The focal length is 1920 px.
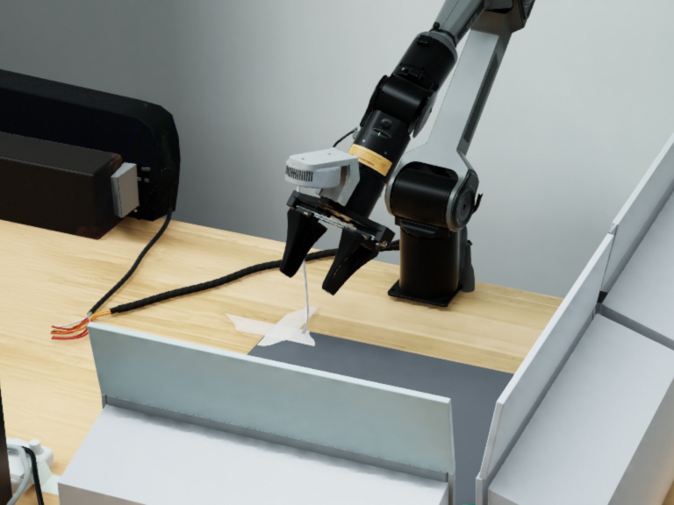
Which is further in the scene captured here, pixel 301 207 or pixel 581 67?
pixel 581 67

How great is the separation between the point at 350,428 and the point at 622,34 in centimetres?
108.3

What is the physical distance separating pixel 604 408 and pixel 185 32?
1285 mm

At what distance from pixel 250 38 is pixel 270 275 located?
570mm

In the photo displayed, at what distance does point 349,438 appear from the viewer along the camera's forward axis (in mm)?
1719

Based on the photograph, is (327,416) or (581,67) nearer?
(327,416)

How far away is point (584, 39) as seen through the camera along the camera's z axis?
2647mm

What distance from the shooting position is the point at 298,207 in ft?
7.260

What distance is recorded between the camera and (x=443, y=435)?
1.669m

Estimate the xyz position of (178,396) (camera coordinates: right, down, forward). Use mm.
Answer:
(-146, 133, 1779)

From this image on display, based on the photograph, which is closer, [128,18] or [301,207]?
[301,207]

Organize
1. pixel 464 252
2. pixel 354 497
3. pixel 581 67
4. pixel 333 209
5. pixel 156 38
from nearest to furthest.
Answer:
1. pixel 354 497
2. pixel 333 209
3. pixel 464 252
4. pixel 581 67
5. pixel 156 38

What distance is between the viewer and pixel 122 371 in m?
1.790

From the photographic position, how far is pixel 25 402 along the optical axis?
7.120 feet

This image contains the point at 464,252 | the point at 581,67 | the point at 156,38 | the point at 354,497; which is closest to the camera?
the point at 354,497

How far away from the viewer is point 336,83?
9.346 feet

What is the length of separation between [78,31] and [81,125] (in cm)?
49.6

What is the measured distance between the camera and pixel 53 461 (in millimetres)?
2051

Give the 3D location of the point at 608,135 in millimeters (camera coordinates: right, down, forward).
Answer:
(380, -164, 2694)

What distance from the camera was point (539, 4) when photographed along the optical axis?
265.3 centimetres

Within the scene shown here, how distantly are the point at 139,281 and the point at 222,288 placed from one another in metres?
0.106

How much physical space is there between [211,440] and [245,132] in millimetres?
1236

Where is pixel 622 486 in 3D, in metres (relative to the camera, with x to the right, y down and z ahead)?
(0.262, 0.215, 1.767)
